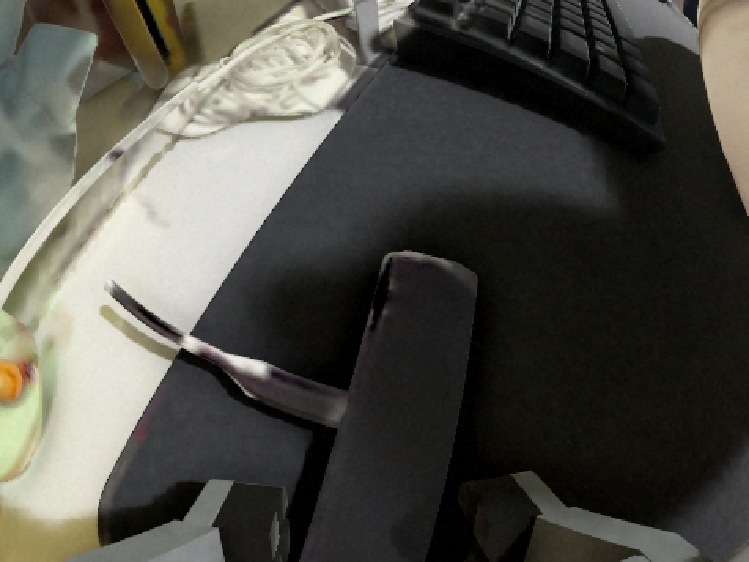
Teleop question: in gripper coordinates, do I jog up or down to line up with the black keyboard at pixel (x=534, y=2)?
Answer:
To aim directly at the black keyboard at pixel (x=534, y=2), the end effector must shift, in its own frame, up.
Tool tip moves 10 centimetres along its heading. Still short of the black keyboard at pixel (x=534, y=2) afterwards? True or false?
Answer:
false
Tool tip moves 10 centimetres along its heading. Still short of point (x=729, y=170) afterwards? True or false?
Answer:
false
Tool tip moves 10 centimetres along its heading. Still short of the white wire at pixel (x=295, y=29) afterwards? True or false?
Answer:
false
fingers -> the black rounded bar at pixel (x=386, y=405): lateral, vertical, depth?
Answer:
Move 0.3 centimetres to the right, 2.0 centimetres up and 0.9 centimetres forward.
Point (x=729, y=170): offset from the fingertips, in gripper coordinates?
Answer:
Measured from the fingertips in gripper coordinates, point (x=729, y=170) lies 21.7 centimetres to the right, 10.3 centimetres up and 6.9 centimetres forward.
